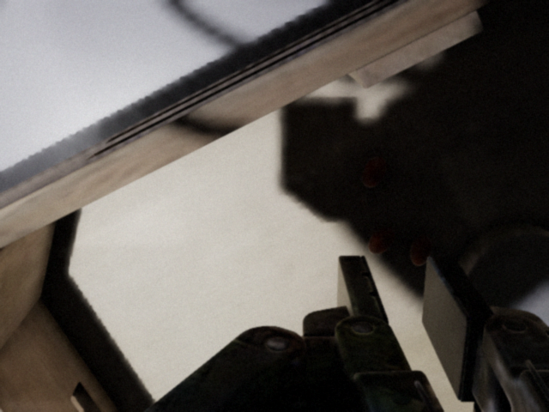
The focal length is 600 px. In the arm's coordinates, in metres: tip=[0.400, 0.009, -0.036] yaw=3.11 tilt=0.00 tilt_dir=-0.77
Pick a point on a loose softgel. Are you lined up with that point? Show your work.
Loose softgel: pixel (369, 178)
Spot straight below the gripper: (371, 242)
Offset right in the picture ≈ -0.003 m
Offset up in the picture ≈ 0.024 m
Picture right, in the arm's axes = (cos(yaw), sin(yaw)) = (cos(3.11), sin(3.11)) = (-1.000, 0.032)
Picture up, in the arm's axes = (-sin(yaw), cos(yaw)) = (-0.032, -1.000)
Move = offset right × picture right + offset up × picture up = -0.003 × (-1.000, 0.032) + 0.024 × (-0.032, -1.000) = (0.002, -0.024) m
New position = tip + move = (0.400, 0.009) + (0.002, -0.024) = (0.402, -0.015) m
Distance to move = √(0.002² + (-0.024)²) = 0.024 m
Lined up (within 0.02 m)? 0.024 ≥ 0.02, so no
